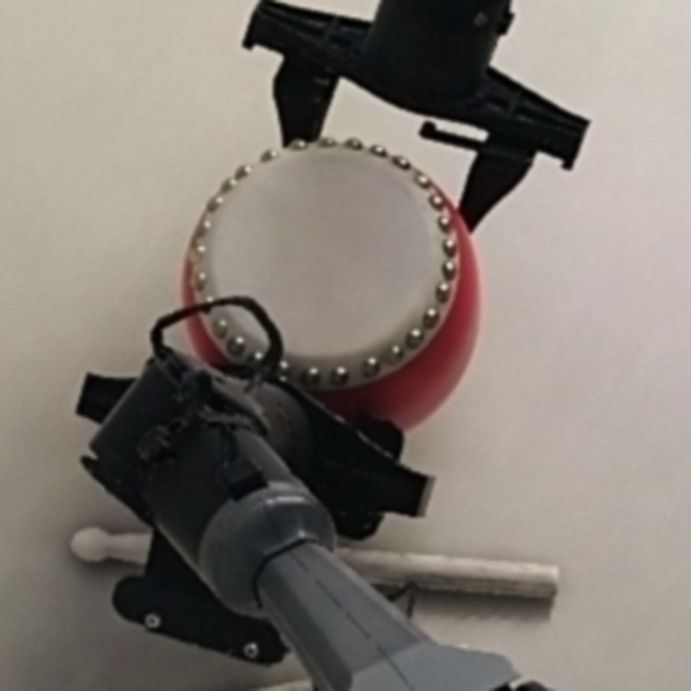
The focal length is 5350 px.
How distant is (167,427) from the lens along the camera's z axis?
2236 millimetres

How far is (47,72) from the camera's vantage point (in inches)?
104.64

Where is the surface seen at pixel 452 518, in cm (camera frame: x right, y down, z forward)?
(5.0, 8.2, 252.3)

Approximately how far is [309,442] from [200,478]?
197mm

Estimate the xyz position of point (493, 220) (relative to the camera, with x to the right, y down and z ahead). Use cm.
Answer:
(7.2, -6.1, 261.1)

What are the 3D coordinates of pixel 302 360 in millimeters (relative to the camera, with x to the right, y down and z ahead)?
(-20, 7, 2418)

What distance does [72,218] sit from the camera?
2.612 meters

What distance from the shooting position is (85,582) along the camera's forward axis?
2505 mm

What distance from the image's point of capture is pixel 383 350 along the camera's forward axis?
2419 millimetres

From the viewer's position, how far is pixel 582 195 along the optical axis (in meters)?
2.619

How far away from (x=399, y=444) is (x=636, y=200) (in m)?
0.257

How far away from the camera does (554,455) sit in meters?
2.541

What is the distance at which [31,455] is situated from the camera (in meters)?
2.542

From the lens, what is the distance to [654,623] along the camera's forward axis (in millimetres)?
2493

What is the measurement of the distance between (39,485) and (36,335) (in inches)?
3.30
